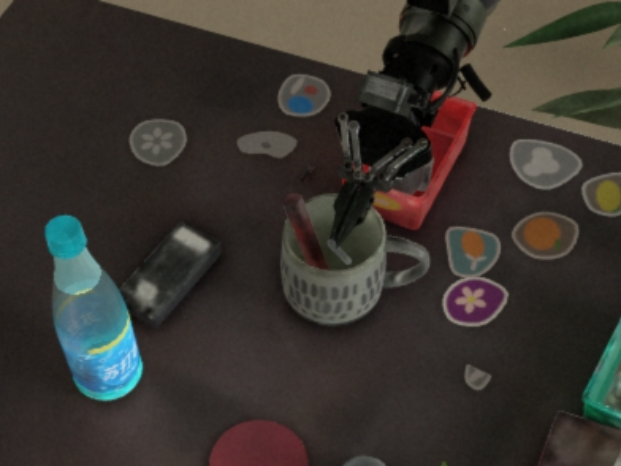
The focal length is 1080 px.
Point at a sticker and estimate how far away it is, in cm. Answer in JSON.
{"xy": [529, 235], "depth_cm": 109.6}
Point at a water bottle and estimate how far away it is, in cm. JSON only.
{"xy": [87, 316], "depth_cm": 92.8}
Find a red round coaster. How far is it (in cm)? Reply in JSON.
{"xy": [273, 462], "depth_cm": 99.3}
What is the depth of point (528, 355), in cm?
102.7
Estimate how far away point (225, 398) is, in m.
1.037
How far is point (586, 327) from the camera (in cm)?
103.7
